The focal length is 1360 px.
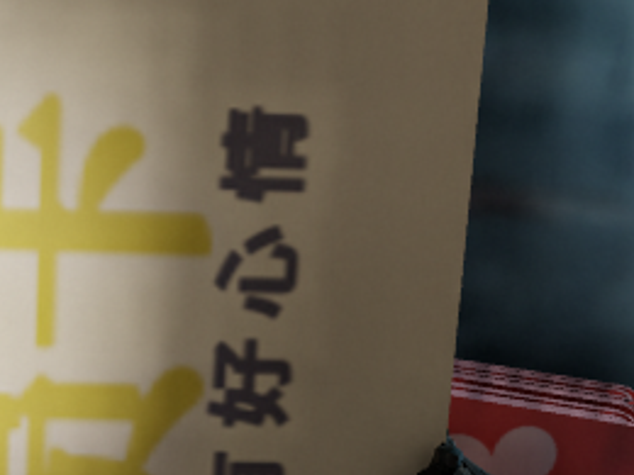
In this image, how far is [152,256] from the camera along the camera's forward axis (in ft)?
0.289

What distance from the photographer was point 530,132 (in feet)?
0.506

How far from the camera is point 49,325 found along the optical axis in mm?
88

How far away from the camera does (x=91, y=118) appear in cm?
8.5

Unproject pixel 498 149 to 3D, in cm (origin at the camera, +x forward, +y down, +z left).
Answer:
(15.5, -1.0, -2.0)

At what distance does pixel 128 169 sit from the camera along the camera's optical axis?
86mm

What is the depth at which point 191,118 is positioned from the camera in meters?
0.086

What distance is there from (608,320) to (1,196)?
9.3cm

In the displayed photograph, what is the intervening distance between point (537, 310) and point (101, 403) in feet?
0.266

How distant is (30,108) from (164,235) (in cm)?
1.2

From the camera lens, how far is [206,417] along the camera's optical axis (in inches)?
3.59

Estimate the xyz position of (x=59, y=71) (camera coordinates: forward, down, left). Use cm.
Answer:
(8.4, -1.0, 1.6)

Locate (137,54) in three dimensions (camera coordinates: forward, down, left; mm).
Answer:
(85, -11, 11)

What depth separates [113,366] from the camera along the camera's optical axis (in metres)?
0.089

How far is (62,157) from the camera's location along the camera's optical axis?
0.086m
